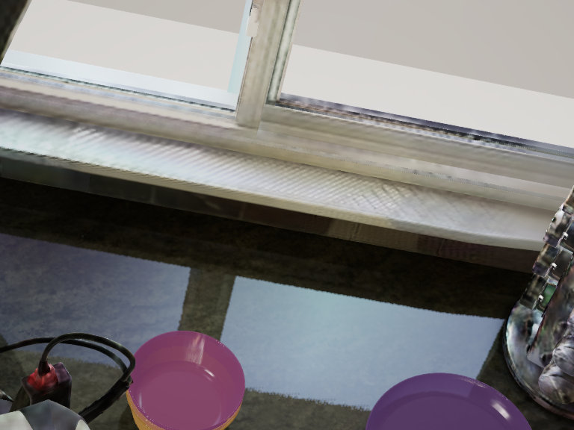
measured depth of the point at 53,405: 1.3 meters
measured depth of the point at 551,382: 1.8 meters
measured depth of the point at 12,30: 1.7 meters
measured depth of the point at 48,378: 1.4 meters
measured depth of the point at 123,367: 1.4 meters
